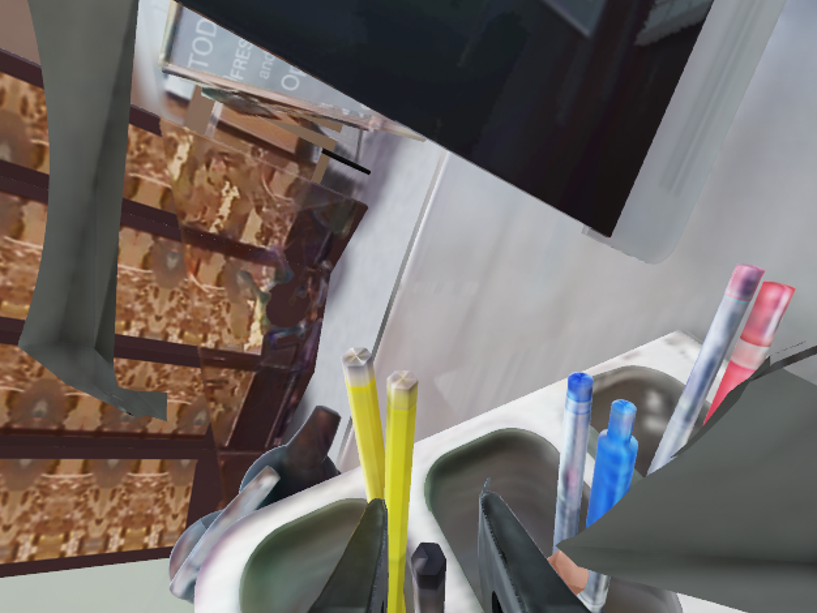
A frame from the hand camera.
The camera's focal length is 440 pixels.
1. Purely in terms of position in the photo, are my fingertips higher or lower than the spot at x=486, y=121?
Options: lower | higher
lower
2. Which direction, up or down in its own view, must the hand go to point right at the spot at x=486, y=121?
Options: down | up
up
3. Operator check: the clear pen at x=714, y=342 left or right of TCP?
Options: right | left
right
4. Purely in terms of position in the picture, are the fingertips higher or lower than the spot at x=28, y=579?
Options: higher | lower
higher
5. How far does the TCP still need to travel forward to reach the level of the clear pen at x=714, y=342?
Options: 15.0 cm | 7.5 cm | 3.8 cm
7.5 cm
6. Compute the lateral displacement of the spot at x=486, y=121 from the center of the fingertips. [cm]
Right: 1.5 cm
